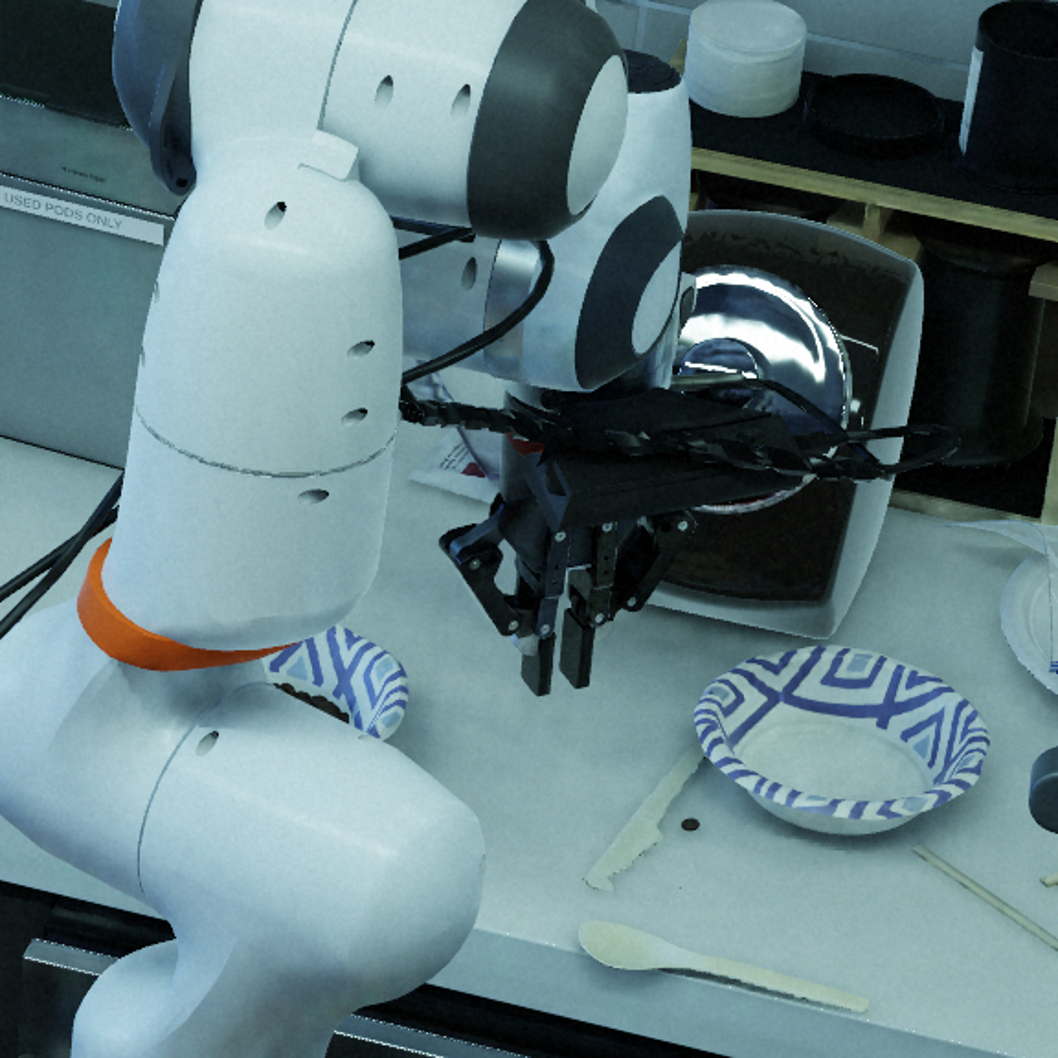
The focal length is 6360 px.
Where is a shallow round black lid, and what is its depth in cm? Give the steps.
Pixel: (866, 105)
Edge pixels: (804, 107), (942, 126)
Span in pixels = sqrt((942 - 804)^2 + (126 - 107)^2) = 139 px
Actual span: about 7.5 cm
Depth = focal length * actual span / span in pixels = 6360 * 7.5 / 139 = 343.2 cm
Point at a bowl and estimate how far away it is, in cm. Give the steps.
Pixel: (856, 711)
Edge pixels: (702, 694), (973, 784)
Span in pixels = sqrt((973 - 702)^2 + (784 - 694)^2) = 286 px
Actual span: about 14.9 cm
Depth = focal length * actual span / span in pixels = 6360 * 14.9 / 286 = 331.3 cm
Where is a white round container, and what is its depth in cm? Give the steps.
Pixel: (724, 70)
Edge pixels: (687, 51), (802, 63)
Span in pixels = sqrt((802 - 687)^2 + (63 - 51)^2) = 116 px
Actual span: about 6.3 cm
Depth = focal length * actual span / span in pixels = 6360 * 6.3 / 116 = 345.4 cm
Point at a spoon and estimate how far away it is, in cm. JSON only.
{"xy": [616, 939], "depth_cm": 315.4}
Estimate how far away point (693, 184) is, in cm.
350.0
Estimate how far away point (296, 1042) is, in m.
2.741
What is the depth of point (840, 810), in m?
3.204
